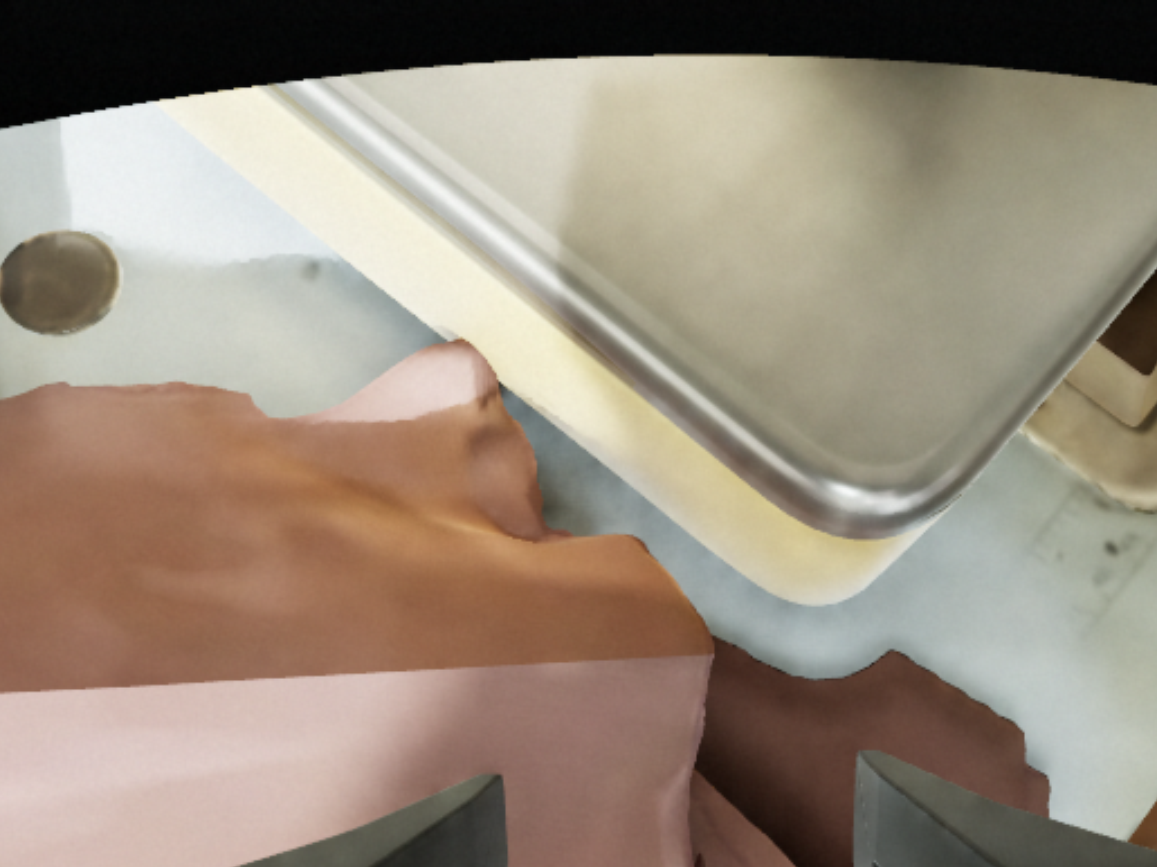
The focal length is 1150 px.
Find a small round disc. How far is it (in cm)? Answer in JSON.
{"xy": [70, 302], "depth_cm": 24.6}
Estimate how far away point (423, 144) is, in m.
0.15
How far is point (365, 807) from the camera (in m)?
0.17
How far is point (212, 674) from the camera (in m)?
0.15
